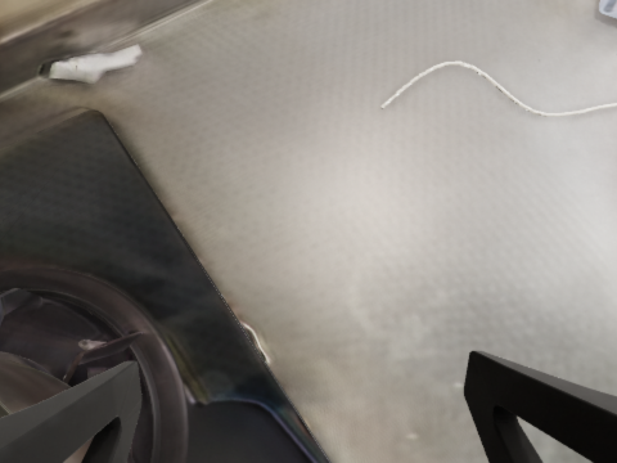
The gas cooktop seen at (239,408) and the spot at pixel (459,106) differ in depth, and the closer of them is the gas cooktop seen at (239,408).
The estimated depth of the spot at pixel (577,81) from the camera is forty-four centimetres.
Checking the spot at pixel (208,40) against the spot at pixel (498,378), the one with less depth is the spot at pixel (498,378).
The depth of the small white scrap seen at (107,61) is thirty-eight centimetres.
